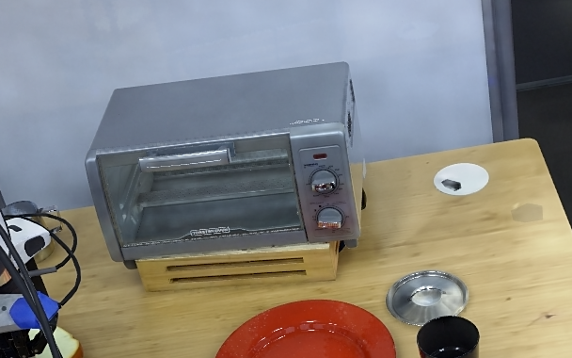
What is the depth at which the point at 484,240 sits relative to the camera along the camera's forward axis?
64.07 inches

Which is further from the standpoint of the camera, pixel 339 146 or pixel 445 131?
pixel 445 131

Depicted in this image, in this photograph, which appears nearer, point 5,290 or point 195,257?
point 5,290

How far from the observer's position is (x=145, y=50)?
1.961m

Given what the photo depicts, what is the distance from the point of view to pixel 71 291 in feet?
4.272

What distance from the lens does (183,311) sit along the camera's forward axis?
1618 mm

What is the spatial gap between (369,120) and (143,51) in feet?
1.459

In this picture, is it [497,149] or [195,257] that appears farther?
[497,149]

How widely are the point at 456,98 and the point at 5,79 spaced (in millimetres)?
844

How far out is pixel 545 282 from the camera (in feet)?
5.006

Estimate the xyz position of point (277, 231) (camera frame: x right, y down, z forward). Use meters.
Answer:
(-0.013, 0.078, 1.577)

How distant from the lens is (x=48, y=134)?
2052 mm

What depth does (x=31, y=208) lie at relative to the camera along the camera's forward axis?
1804mm

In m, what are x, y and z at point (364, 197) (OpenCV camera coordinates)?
(0.132, 0.031, 1.775)

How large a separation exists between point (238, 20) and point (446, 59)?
0.393m

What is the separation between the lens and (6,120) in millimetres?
2034

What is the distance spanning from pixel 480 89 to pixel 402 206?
1.293ft
